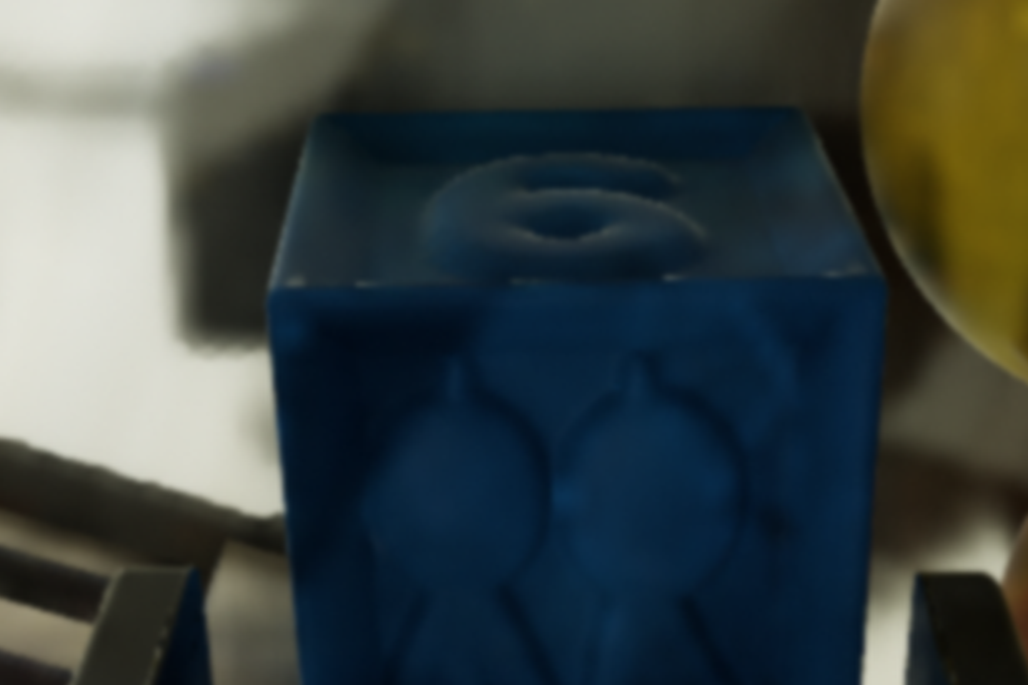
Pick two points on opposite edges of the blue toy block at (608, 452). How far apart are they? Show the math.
True size ≈ 5.4 cm
Endpoints: (279, 457), (877, 449)
Apparent size = √((877 − 279)² + (457 − 449)²) = 598 px
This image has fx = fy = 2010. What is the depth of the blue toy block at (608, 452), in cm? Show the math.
Distance = focal length × true size / apparent size = 2010 × 5.4 / 598 = 18.2 cm
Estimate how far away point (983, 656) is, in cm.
15.6
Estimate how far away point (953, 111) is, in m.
0.175
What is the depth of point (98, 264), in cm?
22.6
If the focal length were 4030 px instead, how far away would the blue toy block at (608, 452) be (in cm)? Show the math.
Distance = focal length × true size / apparent size = 4030 × 5.4 / 598 = 36.4 cm
